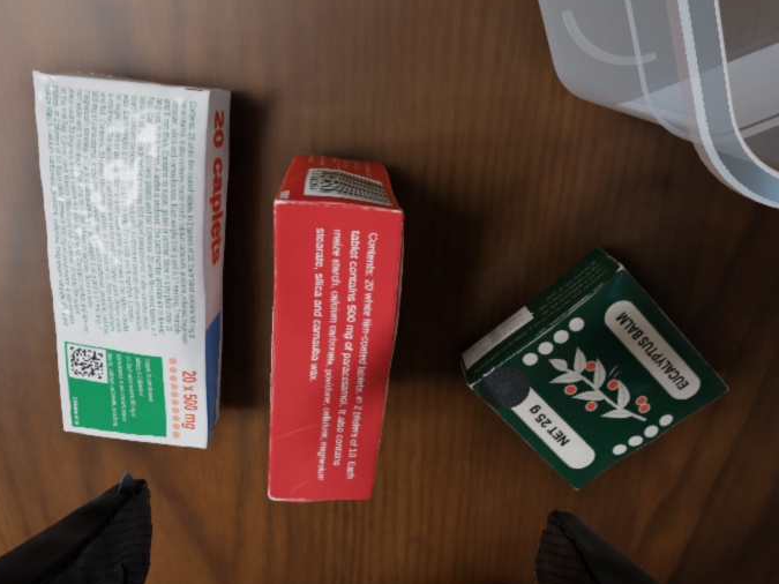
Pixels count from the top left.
Edge to edge, the dark green small box near <564, 344> spans 6.2 cm.
